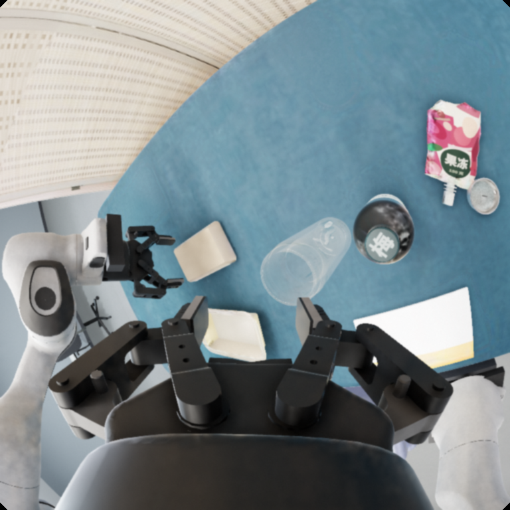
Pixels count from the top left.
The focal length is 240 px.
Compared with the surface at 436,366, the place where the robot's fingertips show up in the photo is higher.
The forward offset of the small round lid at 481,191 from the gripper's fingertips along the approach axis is 10.1 centimeters.
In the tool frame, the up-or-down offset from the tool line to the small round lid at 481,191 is 10.8 centimeters up.
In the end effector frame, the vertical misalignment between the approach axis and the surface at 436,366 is 20.0 centimeters down.
